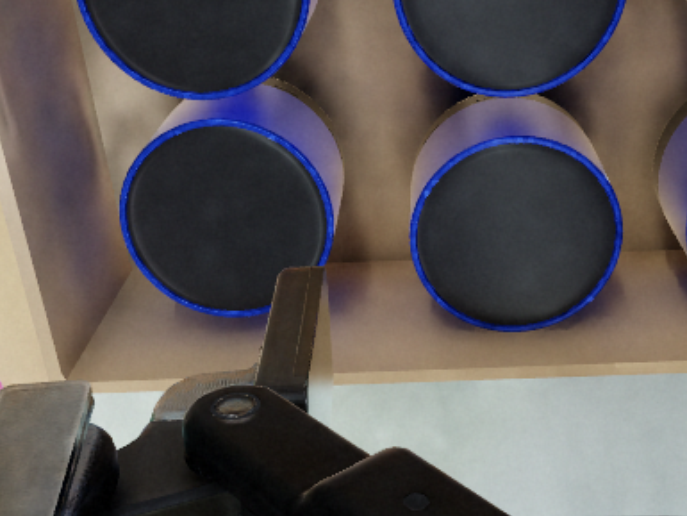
the speaker at (530, 220) → the spot at pixel (616, 352) length ... 0.044m
the spot at pixel (131, 422) distance from viewpoint ... 0.392m
closer to camera (the spot at pixel (400, 258) vs the spot at pixel (616, 352)) ... the spot at pixel (616, 352)
depth order the spot at pixel (341, 111) vs the speaker at (530, 220) - farther ... the spot at pixel (341, 111)
the spot at pixel (275, 306) distance to camera ... 0.141m
camera range to the spot at pixel (38, 172) ... 0.284m
range to the spot at pixel (468, 184) ... 0.278m
